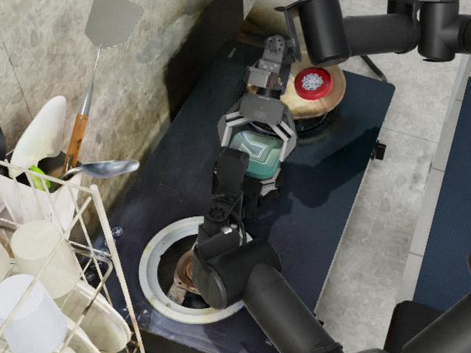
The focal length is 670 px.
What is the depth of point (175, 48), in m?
1.44
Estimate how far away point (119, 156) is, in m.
1.32
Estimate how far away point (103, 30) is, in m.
0.92
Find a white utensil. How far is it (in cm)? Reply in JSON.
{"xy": [32, 151], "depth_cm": 89.5}
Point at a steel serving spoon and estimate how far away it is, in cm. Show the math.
Position in the image: (114, 165)
Opposite edges: (61, 174), (138, 166)
Size in pixels = √((138 - 61)² + (174 - 166)²) = 77 px
Actual size ≈ 10.7 cm
Depth = focal length · actual size / size in pixels = 670 · 10.7 / 77 = 93.1 cm
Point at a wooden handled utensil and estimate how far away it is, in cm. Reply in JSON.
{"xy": [117, 27], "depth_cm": 92.4}
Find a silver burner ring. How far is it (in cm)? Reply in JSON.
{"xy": [176, 227], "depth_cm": 122.0}
